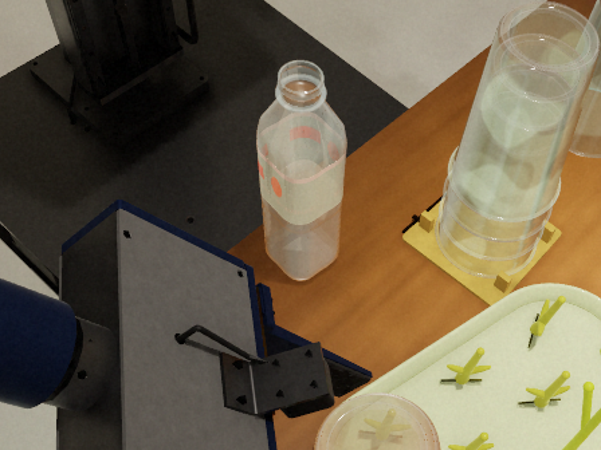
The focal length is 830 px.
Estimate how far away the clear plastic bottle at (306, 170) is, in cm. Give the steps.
Real size ≈ 6.4 cm
Opposite edges: (258, 170), (344, 170)
Apparent size = 344 - 258 = 86 px
Distance from the camera = focal length · real size / apparent size = 830 · 6.4 / 86 = 61.8 cm
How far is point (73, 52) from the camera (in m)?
1.02
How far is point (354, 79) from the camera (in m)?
1.19
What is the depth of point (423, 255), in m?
0.75
